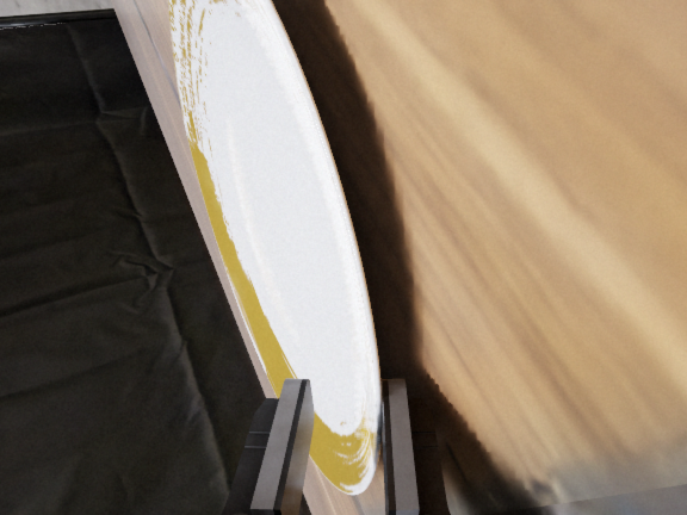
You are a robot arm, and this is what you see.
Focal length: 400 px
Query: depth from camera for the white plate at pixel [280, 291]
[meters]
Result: 0.250 meters
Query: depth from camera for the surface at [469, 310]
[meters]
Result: 0.090 meters
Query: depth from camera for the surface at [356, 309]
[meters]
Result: 0.134 meters
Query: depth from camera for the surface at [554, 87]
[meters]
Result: 0.056 meters
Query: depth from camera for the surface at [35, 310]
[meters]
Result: 0.552 meters
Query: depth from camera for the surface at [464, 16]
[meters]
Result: 0.067 meters
